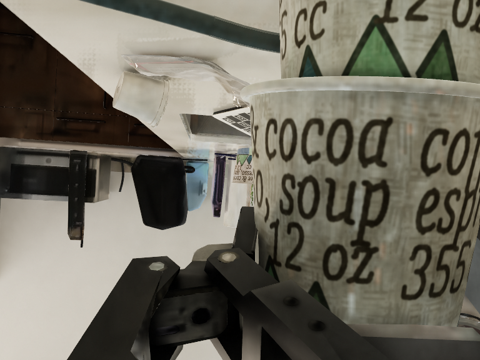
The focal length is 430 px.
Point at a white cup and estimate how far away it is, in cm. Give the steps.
Location: (137, 90)
Edge pixels: (135, 117), (147, 76)
Size in the image = sqrt((147 - 135)^2 + (117 - 76)^2) = 43 px
Real size ≈ 4.2 cm
Depth = focal length * real size / size in the image = 430 * 4.2 / 43 = 42.0 cm
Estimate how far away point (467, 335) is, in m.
0.096
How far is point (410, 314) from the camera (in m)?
0.117
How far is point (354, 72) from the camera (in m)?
0.121
